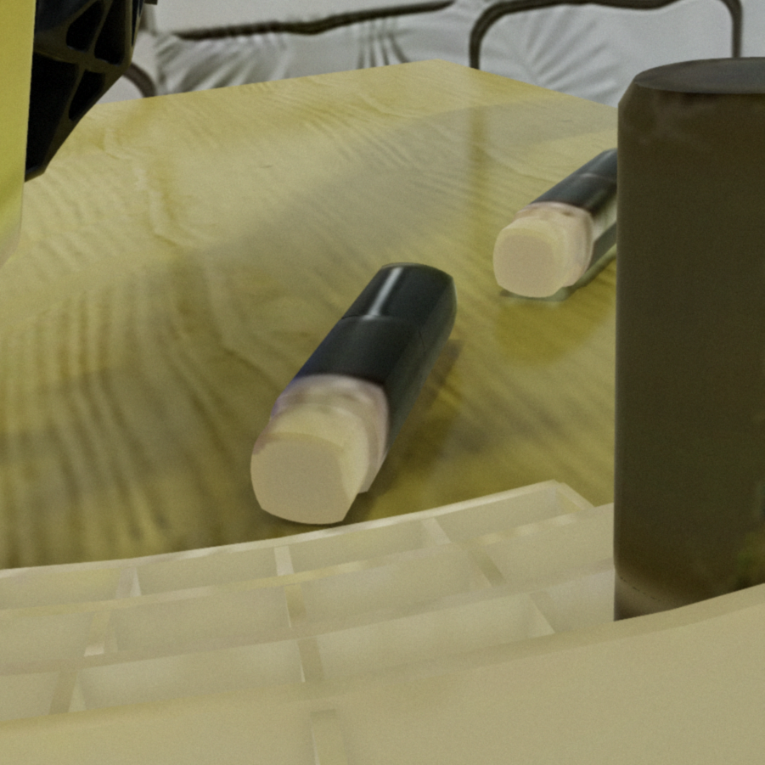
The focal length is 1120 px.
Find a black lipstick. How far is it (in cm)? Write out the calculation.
Pixel: (352, 399)
Endpoints: (284, 389), (391, 446)
Size in pixels = √((391 − 284)² + (446 − 389)²) = 121 px
True size ≈ 2.3 cm
Depth = focal length × true size / size in pixels = 1120 × 2.3 / 121 = 21.3 cm
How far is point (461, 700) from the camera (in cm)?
8.9
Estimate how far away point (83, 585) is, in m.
0.161
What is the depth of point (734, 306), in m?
0.090
